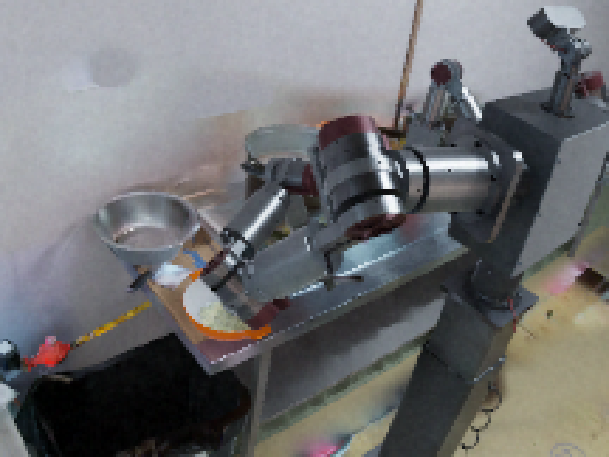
The empty steel bowl at (131, 224) sits 5.0 feet from the camera.
Along the camera's viewing axis, the black trash container at (77, 433) is 4.8 feet out.
The nearer to the camera, of the orange white bowl at (195, 297) and the spot at (568, 52), is the spot at (568, 52).
The spot at (511, 100) has a depth from the camera of 3.3 feet.
In this photo, of the spot at (54, 455) and the spot at (376, 227), the more distant one is the spot at (54, 455).
